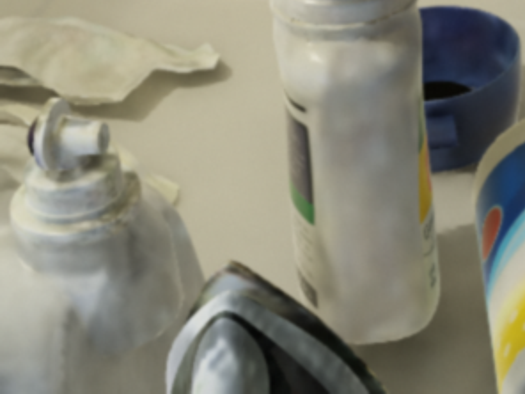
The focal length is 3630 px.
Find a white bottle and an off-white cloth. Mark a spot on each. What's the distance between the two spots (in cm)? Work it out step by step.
White bottle: pixel (344, 173), depth: about 181.5 cm
Off-white cloth: pixel (78, 68), depth: about 215.9 cm
Offset across the image: about 17.6 cm
Depth offset = 215.9 - 181.5 = 34.4 cm
Distance = sqrt(offset across the image^2 + depth offset^2) = sqrt(17.6^2 + 34.4^2) = 38.6 cm
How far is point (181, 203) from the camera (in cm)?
206.3
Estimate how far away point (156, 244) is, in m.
1.693
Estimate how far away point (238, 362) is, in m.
1.533
